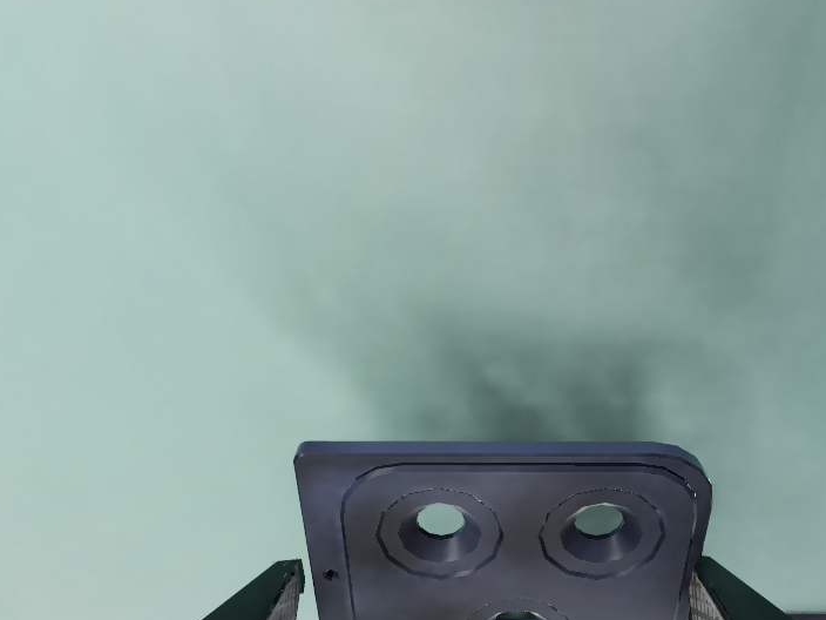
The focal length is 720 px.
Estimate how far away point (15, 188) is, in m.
0.113
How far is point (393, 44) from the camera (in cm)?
9.4
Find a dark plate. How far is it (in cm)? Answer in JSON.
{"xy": [404, 595], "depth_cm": 9.4}
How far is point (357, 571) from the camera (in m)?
0.092
